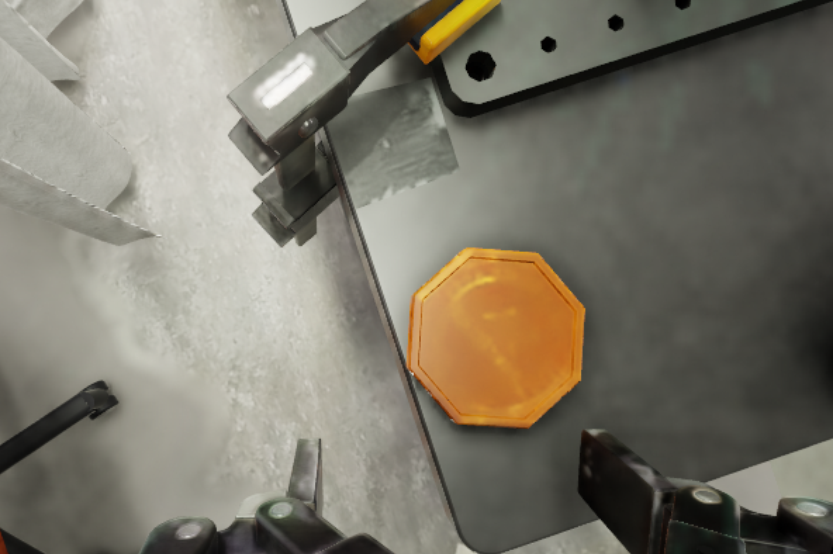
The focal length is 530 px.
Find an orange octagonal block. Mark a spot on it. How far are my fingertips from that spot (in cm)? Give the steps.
Where the fingertips would meet: at (443, 450), depth ≈ 17.1 cm
Orange octagonal block: at (501, 369), depth ≈ 19.3 cm
Ahead = object depth - fingertip depth = 19.3 - 17.1 = 2.2 cm
Right of the fingertips ≈ 2.5 cm
Down from the fingertips ≈ -2.5 cm
Total distance = √(ahead² + right² + down²) = √(2.2² + 2.5² + (-2.5)²) = 4.2 cm
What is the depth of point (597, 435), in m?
0.15
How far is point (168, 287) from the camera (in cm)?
99.4
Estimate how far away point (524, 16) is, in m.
0.19
